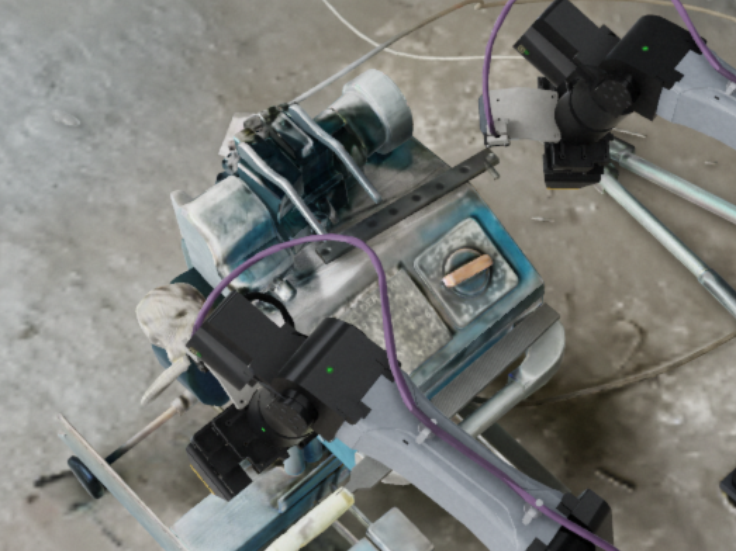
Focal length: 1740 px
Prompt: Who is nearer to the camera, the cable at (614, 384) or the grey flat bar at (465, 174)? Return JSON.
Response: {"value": "grey flat bar"}

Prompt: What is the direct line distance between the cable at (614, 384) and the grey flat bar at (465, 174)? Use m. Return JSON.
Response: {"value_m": 0.94}

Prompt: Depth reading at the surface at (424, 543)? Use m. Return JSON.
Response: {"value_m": 2.45}

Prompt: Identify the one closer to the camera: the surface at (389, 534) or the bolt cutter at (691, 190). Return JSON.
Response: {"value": "surface at (389, 534)"}

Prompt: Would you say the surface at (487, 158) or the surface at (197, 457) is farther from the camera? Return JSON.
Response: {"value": "surface at (487, 158)"}

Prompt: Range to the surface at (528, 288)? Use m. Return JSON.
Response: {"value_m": 1.89}

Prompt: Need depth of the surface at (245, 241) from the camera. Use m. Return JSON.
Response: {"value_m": 1.76}

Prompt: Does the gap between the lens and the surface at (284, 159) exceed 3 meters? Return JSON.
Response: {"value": false}

